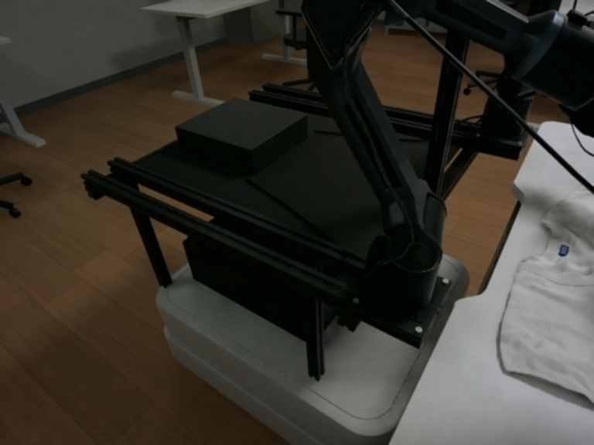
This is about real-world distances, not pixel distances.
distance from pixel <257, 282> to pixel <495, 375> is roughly 24.5 in
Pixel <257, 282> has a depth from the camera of 40.6 in.
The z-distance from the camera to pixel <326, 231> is 29.8 in.
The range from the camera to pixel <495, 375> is 20.9 in.
